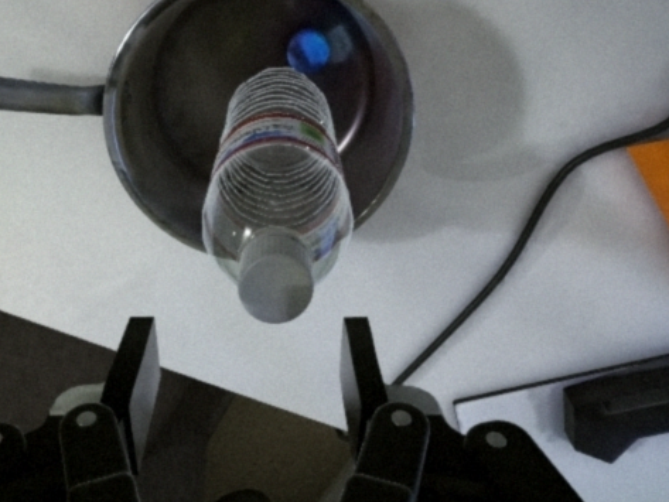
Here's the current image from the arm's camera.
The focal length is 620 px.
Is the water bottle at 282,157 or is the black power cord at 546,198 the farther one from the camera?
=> black power cord
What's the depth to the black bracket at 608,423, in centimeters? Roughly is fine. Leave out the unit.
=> 51
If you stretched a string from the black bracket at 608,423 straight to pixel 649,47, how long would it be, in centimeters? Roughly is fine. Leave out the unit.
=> 28
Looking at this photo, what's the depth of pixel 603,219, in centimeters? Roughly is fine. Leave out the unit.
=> 45
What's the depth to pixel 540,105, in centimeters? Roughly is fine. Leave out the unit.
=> 40
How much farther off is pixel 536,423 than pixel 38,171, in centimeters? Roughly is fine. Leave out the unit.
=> 14
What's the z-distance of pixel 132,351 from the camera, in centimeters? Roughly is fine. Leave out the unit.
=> 15
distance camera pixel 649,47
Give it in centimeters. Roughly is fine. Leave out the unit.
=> 39
